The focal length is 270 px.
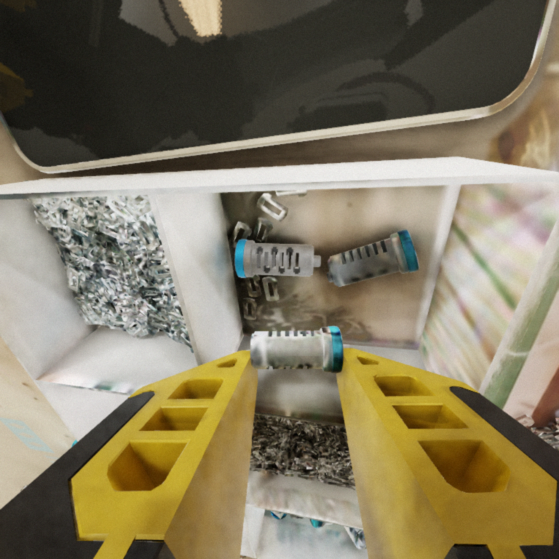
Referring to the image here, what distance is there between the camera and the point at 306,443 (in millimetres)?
153

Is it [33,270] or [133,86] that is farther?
[33,270]

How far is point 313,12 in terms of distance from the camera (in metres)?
0.070

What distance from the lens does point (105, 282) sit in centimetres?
13.2

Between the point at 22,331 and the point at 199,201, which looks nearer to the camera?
the point at 199,201

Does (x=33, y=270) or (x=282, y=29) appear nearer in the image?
(x=282, y=29)

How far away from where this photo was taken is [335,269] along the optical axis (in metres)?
0.098

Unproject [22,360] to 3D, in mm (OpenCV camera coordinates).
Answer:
(-113, 36, 116)

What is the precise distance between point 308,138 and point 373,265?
0.047m

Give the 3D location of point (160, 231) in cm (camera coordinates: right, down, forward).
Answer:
(-3.2, -1.3, 7.0)

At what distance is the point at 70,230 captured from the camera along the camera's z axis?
0.122 meters

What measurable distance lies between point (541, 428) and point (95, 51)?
0.750ft

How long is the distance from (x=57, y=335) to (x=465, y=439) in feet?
0.541

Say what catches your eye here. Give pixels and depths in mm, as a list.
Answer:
- loose lock cylinder (313, 350): 84 mm
- loose wafer (266, 195): 99 mm
- blue capped grey cylinder (252, 263): 100 mm

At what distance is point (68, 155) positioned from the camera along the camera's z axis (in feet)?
0.328

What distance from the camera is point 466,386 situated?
6.3cm

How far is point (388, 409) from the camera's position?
0.055m

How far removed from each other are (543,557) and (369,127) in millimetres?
90
